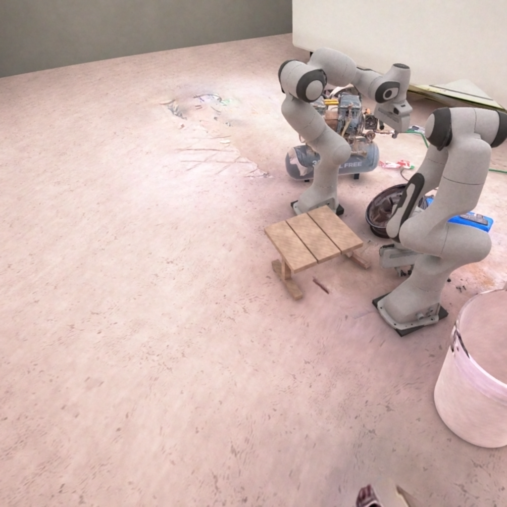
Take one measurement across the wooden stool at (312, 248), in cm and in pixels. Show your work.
Physical size ≈ 36.2 cm
Edges: (273, 267), (352, 230)
Size in pixels = √((352 − 273)² + (267 − 230)²) = 87 px
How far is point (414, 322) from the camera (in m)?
1.328
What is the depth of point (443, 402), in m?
1.069
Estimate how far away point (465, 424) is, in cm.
101.3
